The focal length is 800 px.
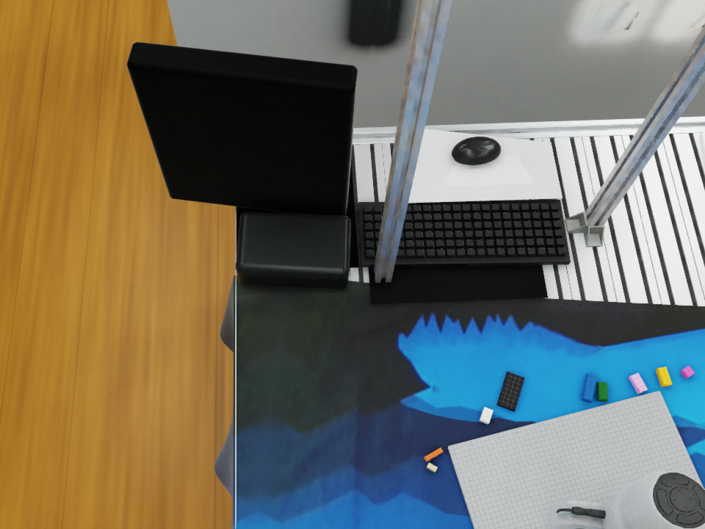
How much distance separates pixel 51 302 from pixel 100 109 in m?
0.660

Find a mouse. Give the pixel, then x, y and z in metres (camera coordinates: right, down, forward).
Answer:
(482, 149), at (0.249, -0.220, 1.547)

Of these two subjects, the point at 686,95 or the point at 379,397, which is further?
the point at 379,397

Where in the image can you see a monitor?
[244,106]

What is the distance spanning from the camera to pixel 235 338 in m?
1.410

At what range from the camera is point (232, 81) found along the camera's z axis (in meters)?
1.163

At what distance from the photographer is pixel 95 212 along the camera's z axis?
7.684ft

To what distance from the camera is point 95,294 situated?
2.233 metres

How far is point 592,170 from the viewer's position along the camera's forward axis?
62.59 inches

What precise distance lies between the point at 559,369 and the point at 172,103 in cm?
79.4

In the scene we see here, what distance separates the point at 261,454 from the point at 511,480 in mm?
412

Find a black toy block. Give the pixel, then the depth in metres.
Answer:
(504, 401), 1.377 metres

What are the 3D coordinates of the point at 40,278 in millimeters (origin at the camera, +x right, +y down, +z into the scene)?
(-890, 41, 2245)

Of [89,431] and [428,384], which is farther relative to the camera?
[89,431]

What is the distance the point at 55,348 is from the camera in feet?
7.088

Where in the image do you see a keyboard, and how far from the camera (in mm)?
(488, 225), 1501 mm

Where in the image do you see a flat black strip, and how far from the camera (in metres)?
(504, 282), 1.475 metres

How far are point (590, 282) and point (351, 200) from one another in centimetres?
46.6

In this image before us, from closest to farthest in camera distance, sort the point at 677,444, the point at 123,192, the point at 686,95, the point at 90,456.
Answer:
the point at 686,95, the point at 677,444, the point at 90,456, the point at 123,192

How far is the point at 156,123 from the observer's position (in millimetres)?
1283

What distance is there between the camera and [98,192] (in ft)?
7.778

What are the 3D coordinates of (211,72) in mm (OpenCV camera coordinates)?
(-205, -280, 1157)

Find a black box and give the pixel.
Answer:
[324, 256]
